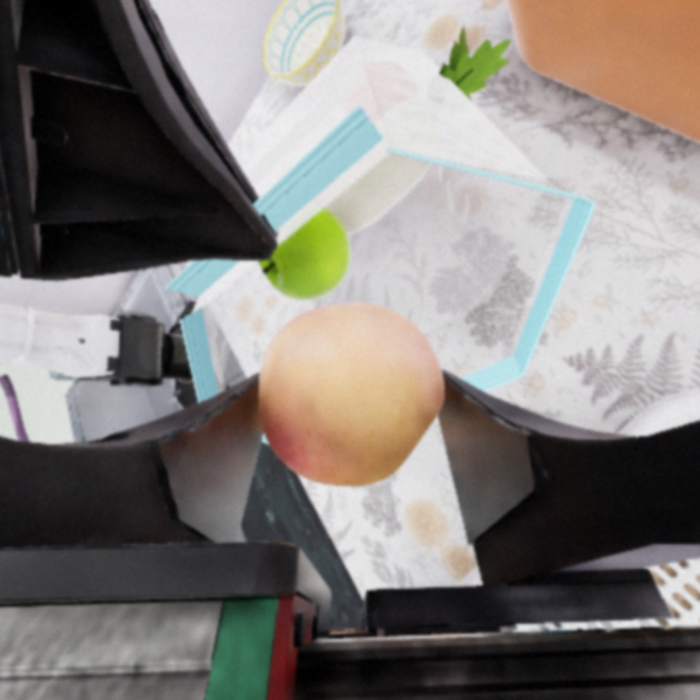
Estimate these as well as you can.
* **Euclidean the spot at pixel <538, 133>–the pink orange peach seen at <384, 388>:** 31.7 cm
* **Euclidean the spot at pixel <78, 213>–the spot at pixel <405, 553>:** 34.9 cm
* **Euclidean the spot at pixel <629, 90>–the spot at pixel <294, 359>:** 30.5 cm
* **Euclidean the spot at pixel <113, 622>–the spot at pixel <274, 433>:** 9.3 cm
* **the pink orange peach seen at <384, 388> depth value:** 10.5 cm
* **the spot at pixel <405, 553> depth:** 31.9 cm
* **measured depth of the spot at pixel <113, 622>:** 2.6 cm
